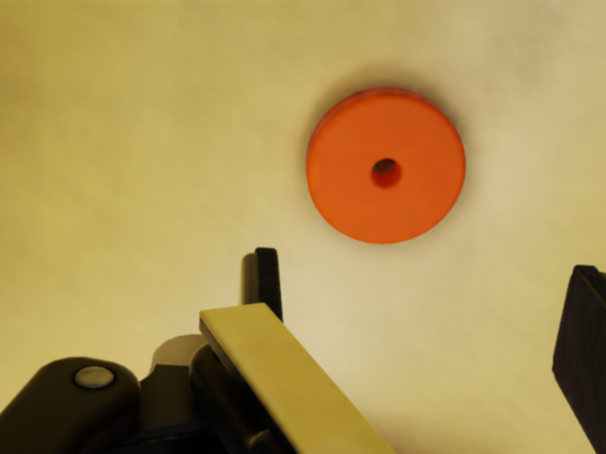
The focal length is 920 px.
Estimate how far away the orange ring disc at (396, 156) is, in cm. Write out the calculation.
Physical size ≈ 3.6 cm
Edge pixels: (318, 209), (450, 121)
Size in pixels = sqrt((450 - 318)^2 + (209 - 121)^2) = 159 px
Distance = focal length * physical size / size in pixels = 920 * 3.6 / 159 = 20.8 cm
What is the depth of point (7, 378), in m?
0.25
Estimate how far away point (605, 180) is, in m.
0.22
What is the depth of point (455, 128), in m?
0.21
